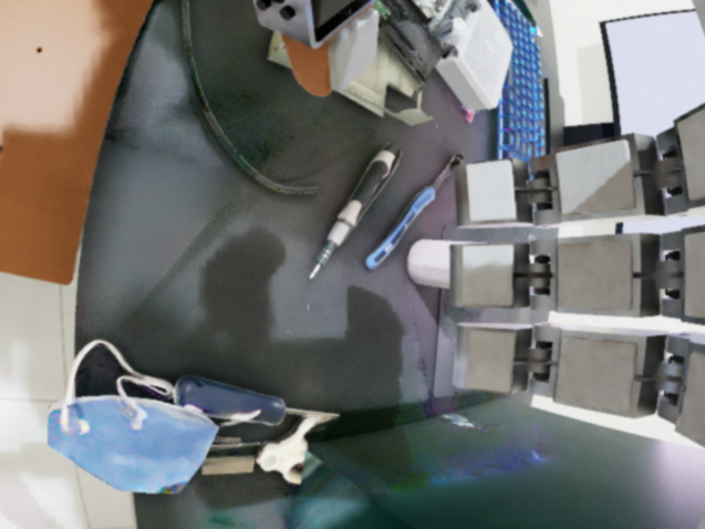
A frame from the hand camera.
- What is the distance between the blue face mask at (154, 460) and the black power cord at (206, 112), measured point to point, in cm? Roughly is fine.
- approximately 24 centimeters
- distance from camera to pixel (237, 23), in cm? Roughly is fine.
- approximately 24 centimeters
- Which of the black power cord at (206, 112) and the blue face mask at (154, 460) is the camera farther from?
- the black power cord
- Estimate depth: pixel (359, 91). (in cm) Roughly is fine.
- approximately 31 centimeters
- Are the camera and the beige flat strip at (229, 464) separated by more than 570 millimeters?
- no
